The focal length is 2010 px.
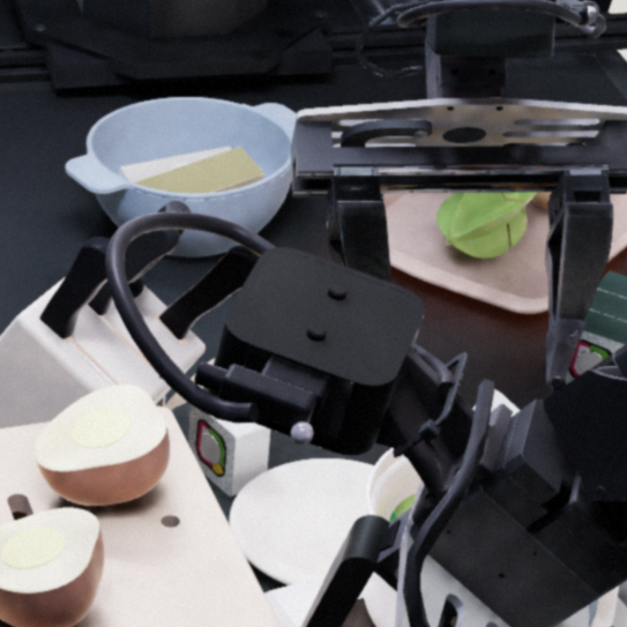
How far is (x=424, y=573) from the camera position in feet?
1.764

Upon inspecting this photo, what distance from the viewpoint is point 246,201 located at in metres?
1.115

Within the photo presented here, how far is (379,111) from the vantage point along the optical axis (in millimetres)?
847

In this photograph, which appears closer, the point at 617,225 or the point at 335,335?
the point at 335,335

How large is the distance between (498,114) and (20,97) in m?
0.519

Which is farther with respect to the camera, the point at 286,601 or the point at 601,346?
the point at 601,346

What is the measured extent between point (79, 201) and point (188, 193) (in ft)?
0.378

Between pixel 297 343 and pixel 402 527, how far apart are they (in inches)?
4.20

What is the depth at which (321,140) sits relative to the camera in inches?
33.60

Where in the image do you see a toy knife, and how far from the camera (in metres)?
[224, 274], 0.862 metres

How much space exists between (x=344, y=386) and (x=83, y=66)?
0.805m

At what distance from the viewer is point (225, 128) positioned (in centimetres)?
120.4

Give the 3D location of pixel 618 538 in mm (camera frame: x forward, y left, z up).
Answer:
(522, -80, -59)

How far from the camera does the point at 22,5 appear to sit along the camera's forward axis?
1.335 metres

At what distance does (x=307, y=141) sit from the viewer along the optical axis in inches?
33.58

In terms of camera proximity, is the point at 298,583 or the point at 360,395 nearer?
the point at 360,395

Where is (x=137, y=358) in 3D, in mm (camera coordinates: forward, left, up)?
(863, 75, -19)

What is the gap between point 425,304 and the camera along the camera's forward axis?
1.127m
